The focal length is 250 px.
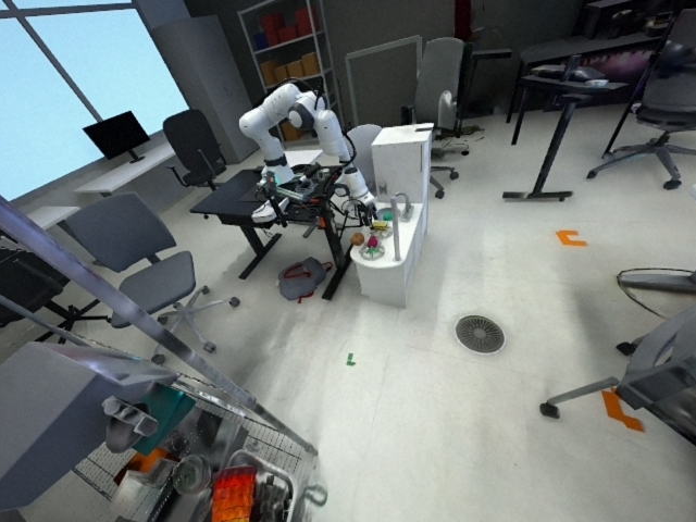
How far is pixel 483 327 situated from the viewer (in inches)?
56.27

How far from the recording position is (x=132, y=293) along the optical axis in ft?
4.690

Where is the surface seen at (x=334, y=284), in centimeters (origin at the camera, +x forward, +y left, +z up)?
(179.8, 11.1, -16.3)

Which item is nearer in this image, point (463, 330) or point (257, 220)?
point (257, 220)

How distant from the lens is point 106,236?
1411 mm

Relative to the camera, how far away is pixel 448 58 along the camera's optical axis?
1886 millimetres

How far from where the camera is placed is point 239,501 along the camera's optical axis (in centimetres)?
77.4

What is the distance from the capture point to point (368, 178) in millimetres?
1810

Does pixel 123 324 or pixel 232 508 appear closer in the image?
pixel 232 508

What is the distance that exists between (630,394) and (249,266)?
2.172 m

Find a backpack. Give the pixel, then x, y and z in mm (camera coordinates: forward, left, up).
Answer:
(308, 277), at (1851, 312, -120)

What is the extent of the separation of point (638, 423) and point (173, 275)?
232.9 cm

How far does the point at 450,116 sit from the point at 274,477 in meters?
2.551

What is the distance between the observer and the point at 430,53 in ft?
6.553

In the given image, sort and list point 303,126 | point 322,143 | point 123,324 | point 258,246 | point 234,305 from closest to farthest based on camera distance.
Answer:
point 303,126
point 322,143
point 123,324
point 234,305
point 258,246

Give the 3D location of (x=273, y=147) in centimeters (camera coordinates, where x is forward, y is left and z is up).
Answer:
(131.9, 41.3, 62.2)

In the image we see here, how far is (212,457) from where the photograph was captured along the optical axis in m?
0.943

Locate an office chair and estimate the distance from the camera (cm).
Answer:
[104,223], 139.1 cm

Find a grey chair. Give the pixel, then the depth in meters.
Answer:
[439,73], 2.010 meters

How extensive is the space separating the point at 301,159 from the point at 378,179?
810mm
